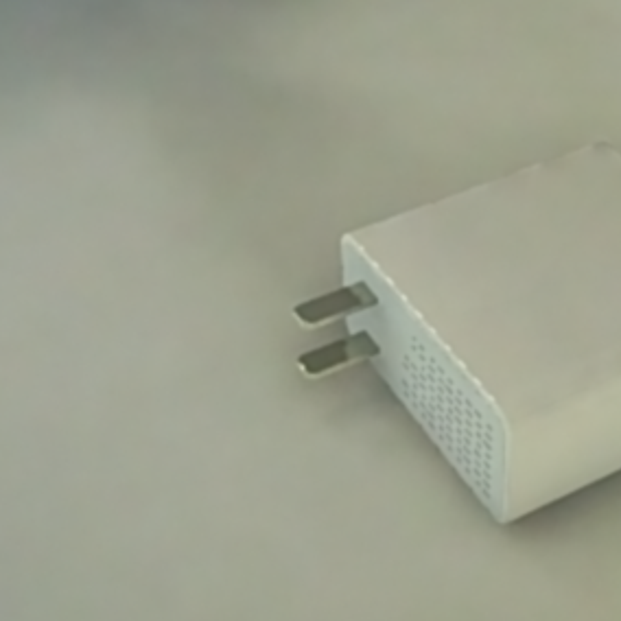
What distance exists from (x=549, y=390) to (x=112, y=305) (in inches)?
4.13

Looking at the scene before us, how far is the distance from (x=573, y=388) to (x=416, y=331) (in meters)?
0.031

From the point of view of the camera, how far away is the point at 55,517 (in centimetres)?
26.1

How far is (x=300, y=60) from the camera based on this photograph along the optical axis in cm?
37.1

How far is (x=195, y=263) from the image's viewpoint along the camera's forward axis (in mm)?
311

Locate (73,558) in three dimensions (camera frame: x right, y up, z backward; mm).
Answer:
(-40, -42, -254)

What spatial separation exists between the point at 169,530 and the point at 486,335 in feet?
0.213

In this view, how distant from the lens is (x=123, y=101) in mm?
360

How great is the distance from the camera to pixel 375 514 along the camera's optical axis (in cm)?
25.7

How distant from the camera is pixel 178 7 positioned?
1.295 ft

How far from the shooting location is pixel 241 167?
1.105 ft

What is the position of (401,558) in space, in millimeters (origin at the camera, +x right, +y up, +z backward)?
(16, -42, -249)

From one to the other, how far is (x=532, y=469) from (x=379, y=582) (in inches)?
1.26

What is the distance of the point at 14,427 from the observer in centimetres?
27.8

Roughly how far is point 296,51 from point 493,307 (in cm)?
14.4

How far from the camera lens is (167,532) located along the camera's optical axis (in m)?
0.257

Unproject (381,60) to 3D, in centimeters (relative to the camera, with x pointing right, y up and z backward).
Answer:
(1.8, 6.5, -36.9)
